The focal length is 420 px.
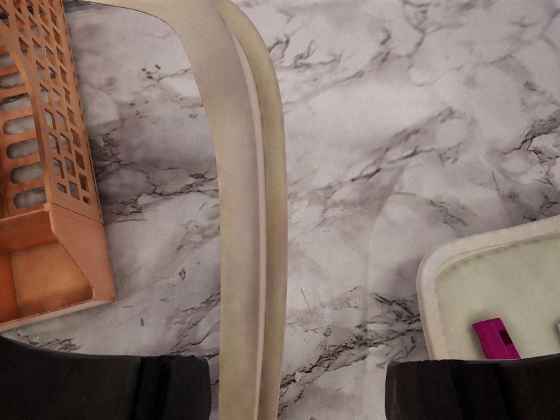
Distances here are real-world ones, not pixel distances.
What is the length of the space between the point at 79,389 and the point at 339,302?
33.9cm

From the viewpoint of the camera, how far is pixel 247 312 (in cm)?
16.5

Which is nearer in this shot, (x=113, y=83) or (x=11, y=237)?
(x=11, y=237)

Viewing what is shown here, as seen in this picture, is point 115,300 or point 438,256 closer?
point 438,256

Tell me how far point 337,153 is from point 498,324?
0.205 m

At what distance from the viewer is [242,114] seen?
15.4 centimetres

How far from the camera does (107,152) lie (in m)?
0.407

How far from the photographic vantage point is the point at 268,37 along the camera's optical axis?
432 mm

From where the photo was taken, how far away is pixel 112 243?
0.389 m

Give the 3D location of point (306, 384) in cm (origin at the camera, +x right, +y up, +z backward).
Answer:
(2.3, -15.0, -36.2)

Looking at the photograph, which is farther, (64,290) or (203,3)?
(64,290)

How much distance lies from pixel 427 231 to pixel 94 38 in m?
0.378

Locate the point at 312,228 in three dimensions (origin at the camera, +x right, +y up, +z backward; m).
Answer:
(0.030, -0.017, -0.390)

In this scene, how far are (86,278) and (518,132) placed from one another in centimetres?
41.2

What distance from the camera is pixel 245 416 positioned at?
18.3cm

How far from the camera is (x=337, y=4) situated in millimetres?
439

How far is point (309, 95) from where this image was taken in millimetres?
418

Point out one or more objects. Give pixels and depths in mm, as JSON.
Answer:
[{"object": "orange file organizer", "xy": [23, 276], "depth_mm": 381}, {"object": "purple scoop", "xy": [491, 345], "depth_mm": 340}]
